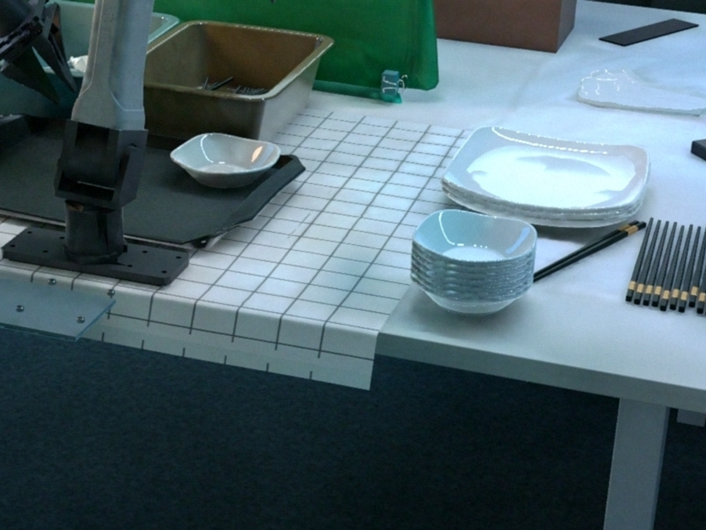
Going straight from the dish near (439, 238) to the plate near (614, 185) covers 0.4 metres.
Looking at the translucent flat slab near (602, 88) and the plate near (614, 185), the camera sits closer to the plate.
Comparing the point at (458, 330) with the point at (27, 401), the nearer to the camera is the point at (458, 330).
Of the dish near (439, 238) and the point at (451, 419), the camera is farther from the point at (451, 419).
